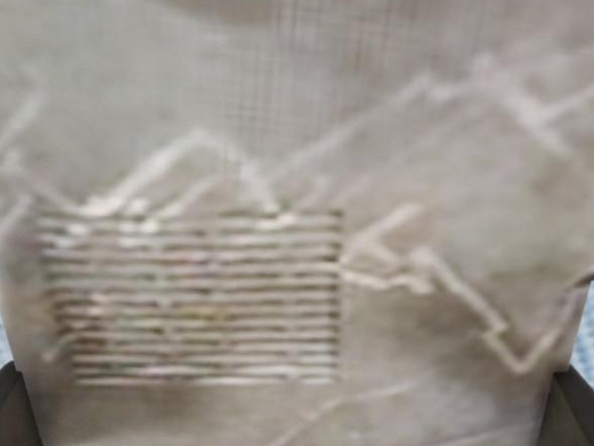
Could you tell me how far apart the spot at pixel [515, 259] and the spot at pixel [340, 53] really are?
Answer:
Around 36 mm
From the viewpoint of this shot, is the spot at pixel [69, 360] under 300 mm away?
Answer:
Yes
Along the optical axis, what's the offset from the spot at pixel [515, 259] to the spot at pixel [194, 420]?
Answer:
Around 21 mm
Farther one, the spot at pixel [385, 353] or the spot at pixel [102, 106]?
Answer:
The spot at pixel [385, 353]
Would the spot at pixel [340, 53] be more than 230 mm from the camera in this shot?
Answer:
No
Please give distance of the spot at pixel [287, 326] from the spot at pixel [385, 353].
Answer:
Around 14 mm
